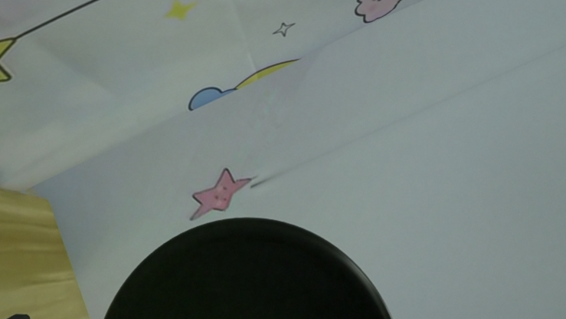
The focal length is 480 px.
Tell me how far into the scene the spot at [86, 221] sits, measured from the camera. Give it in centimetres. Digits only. 69.8
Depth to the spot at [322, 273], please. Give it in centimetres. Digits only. 12.7
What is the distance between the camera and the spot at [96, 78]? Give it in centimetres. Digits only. 45.9
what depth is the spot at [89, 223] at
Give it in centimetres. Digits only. 69.7
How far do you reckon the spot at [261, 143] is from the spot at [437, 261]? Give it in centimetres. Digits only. 30.2
